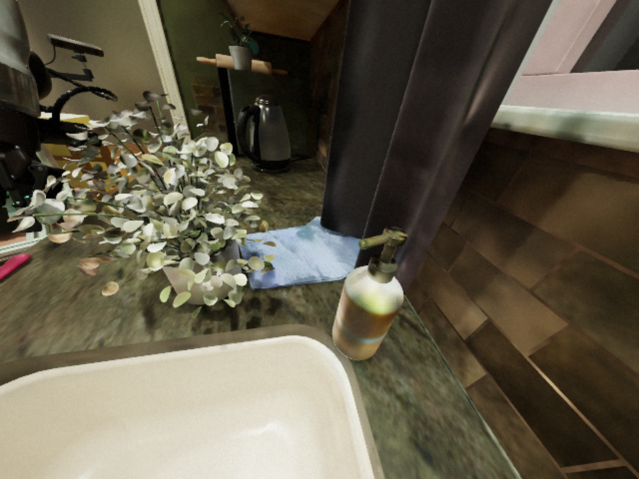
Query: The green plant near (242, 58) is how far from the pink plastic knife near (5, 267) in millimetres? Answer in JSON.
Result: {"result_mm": 853}
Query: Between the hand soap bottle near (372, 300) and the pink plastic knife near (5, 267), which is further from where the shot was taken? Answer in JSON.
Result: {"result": "pink plastic knife"}
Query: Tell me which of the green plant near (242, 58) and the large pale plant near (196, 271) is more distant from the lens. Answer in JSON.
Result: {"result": "green plant"}
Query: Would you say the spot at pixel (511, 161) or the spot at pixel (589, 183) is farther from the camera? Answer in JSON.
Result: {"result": "spot at pixel (511, 161)"}
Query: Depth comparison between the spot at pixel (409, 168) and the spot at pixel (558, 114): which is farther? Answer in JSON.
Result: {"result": "spot at pixel (409, 168)"}
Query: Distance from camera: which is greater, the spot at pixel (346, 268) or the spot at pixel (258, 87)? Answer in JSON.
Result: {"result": "spot at pixel (258, 87)"}
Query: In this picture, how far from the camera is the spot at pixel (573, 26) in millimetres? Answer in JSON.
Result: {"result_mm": 211}
